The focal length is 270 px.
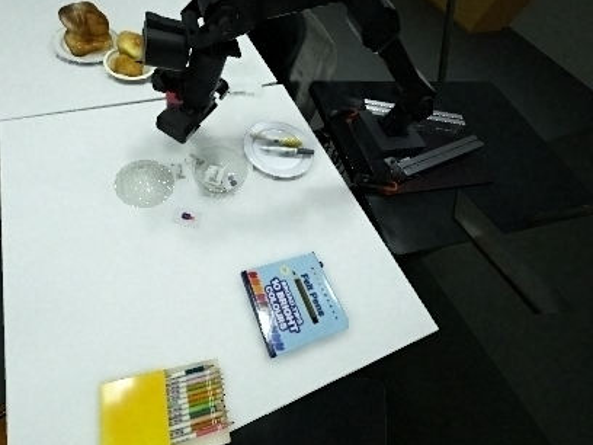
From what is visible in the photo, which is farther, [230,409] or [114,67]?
[114,67]

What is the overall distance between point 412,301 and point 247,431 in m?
0.463

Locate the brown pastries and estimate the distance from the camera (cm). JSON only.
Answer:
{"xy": [77, 18], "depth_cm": 60.7}

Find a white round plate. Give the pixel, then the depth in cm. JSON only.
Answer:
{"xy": [272, 166], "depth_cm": 68.6}

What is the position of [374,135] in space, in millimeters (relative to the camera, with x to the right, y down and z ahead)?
(189, -222, 767)

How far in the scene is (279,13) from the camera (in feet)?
1.318

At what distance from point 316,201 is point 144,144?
17.20 inches

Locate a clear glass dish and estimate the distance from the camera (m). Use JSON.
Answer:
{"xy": [147, 189], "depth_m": 0.517}

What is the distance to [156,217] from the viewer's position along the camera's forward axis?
0.520 m

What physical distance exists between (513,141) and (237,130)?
864 millimetres

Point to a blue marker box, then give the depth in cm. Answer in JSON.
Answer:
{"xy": [289, 310], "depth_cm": 51.2}

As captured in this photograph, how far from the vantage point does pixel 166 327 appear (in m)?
0.435

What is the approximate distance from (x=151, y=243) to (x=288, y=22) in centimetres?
101.8

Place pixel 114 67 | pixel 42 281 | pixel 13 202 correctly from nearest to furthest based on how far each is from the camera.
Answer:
pixel 42 281
pixel 13 202
pixel 114 67

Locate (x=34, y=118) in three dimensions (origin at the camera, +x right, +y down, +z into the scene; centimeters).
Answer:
(-61.6, -25.0, 52.2)

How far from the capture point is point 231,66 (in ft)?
2.686

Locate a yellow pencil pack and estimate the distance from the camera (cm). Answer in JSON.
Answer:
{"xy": [143, 432], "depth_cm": 35.2}

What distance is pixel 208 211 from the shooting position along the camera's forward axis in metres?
0.569

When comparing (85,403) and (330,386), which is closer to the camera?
(85,403)

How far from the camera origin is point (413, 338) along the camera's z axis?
23.47 inches

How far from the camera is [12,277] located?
374mm

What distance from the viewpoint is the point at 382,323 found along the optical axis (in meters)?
0.588

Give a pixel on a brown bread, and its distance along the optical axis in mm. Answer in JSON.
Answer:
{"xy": [85, 48], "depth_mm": 642}
